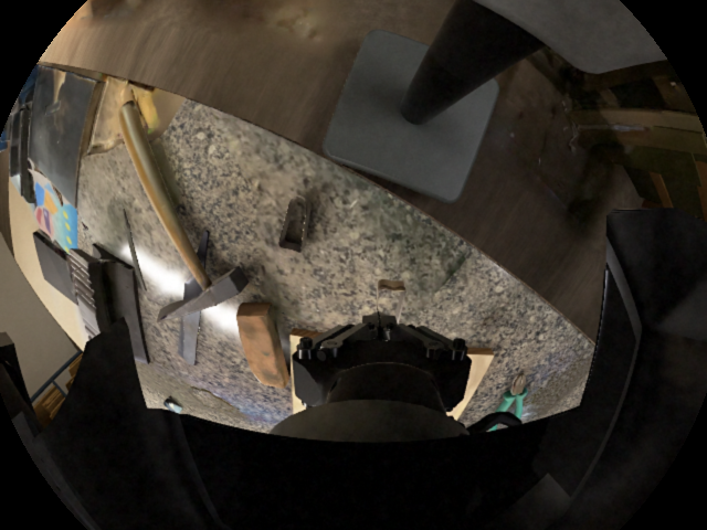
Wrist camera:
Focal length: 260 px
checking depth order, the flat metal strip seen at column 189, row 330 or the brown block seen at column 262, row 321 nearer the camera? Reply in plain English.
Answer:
The brown block is nearer.
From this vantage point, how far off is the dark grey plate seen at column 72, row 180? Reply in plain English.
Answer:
Close to 24.6 cm.
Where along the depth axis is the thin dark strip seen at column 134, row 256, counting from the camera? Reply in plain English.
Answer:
It's about 29.1 cm away.
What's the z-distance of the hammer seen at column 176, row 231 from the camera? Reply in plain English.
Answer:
Roughly 25.0 cm.
